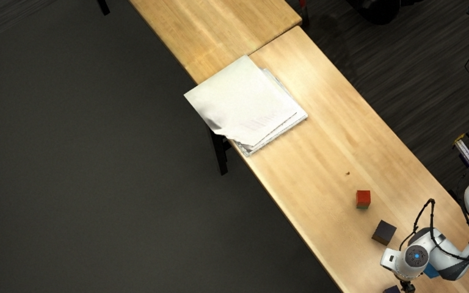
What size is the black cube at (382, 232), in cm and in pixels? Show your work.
Physical span ≈ 6.6 cm
Edge pixels: (376, 228), (391, 237)
Span in the image = √((391 - 376)² + (237 - 228)²) = 17 px
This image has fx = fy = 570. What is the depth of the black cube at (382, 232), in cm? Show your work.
Distance from the camera = focal length · physical span / span in the image = 570 · 6.6 / 17 = 221.3 cm
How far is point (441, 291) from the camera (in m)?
2.174
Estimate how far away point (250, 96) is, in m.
2.524
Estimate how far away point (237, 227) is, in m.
3.368
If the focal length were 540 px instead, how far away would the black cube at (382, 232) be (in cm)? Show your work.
Distance from the camera = focal length · physical span / span in the image = 540 · 6.6 / 17 = 209.6 cm
